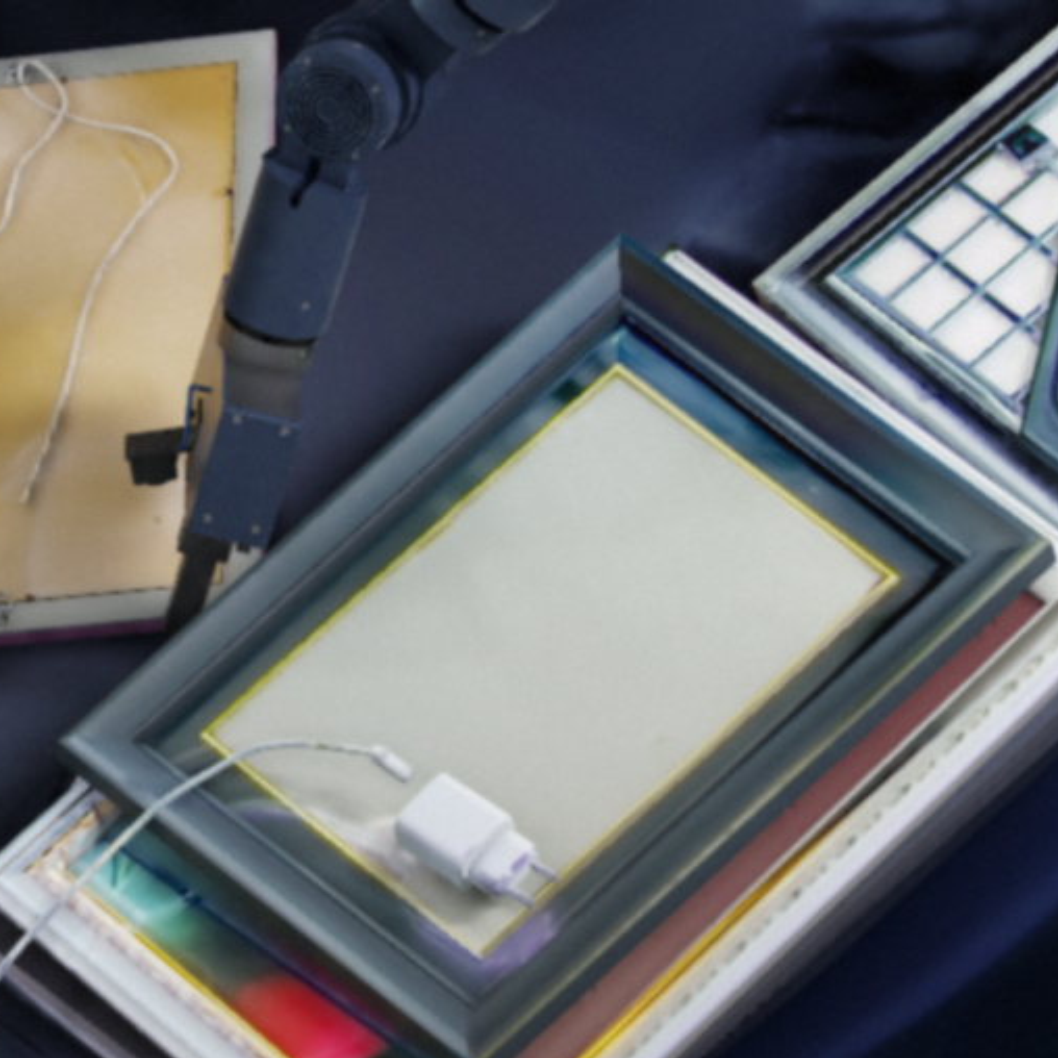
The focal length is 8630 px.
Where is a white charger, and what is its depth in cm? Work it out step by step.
Position in the image: (480, 838)
Endpoints: (410, 801), (524, 877)
Apparent span = sqrt((524 - 410)^2 + (877 - 801)^2) = 137 px
Actual span: about 7.0 cm
Distance = focal length * actual span / apparent span = 8630 * 7.0 / 137 = 440.9 cm
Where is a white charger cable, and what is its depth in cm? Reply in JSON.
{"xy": [380, 754], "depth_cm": 438.3}
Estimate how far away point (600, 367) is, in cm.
453.3
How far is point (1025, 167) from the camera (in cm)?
459.4
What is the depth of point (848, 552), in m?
4.44
